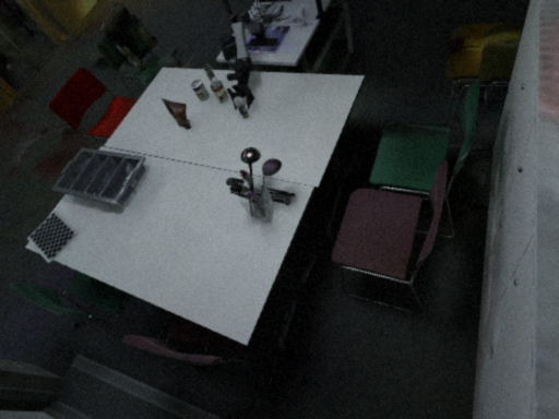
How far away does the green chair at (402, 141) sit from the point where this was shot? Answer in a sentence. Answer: The green chair at (402, 141) appears at a camera distance of 1.98 metres.
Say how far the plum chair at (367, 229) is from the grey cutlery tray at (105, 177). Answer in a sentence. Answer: The 3D distance between the plum chair at (367, 229) and the grey cutlery tray at (105, 177) comes to 1.50 metres.
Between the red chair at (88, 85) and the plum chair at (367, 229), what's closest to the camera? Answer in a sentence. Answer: Checking the red chair at (88, 85) against the plum chair at (367, 229), the one with less depth is the plum chair.
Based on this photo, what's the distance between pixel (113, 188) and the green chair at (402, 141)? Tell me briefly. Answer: Straight-line distance, pixel (113, 188) to the green chair at (402, 141): 1.64 metres.
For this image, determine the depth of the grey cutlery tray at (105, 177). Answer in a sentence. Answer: Seen from the camera, the grey cutlery tray at (105, 177) lies at a depth of 2.04 metres.
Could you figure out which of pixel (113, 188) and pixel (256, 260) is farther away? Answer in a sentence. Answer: Ranking pixel (113, 188) and pixel (256, 260) by depth, the farther comes out as pixel (113, 188).
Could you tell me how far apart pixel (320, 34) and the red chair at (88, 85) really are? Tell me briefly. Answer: Straight-line distance, pixel (320, 34) to the red chair at (88, 85): 1.94 metres.
